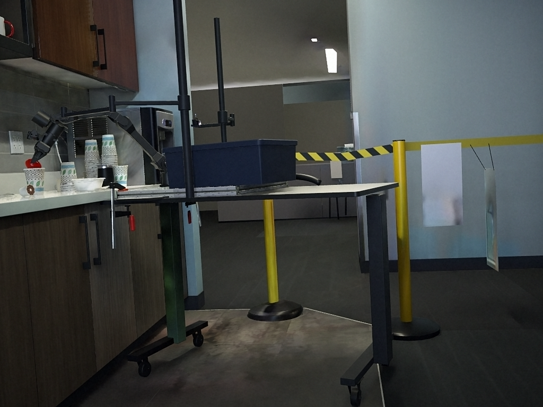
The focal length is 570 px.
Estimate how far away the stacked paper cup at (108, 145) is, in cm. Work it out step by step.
Actual size ≈ 11.8 cm
Opposite edges: (108, 134), (109, 155)
Apparent size = √((109 − 108)² + (155 − 134)²) = 21 px
Depth = focal length × actual size ÷ apparent size = 570 × 11.8 ÷ 21 = 320.3 cm
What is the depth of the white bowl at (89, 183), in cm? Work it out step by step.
Actual size ≈ 12.3 cm
Opposite edges: (74, 185), (102, 184)
Apparent size = √((102 − 74)² + (185 − 184)²) = 28 px
Depth = focal length × actual size ÷ apparent size = 570 × 12.3 ÷ 28 = 250.4 cm
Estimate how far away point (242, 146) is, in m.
2.193
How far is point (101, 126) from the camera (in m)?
3.258
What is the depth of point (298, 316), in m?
3.466
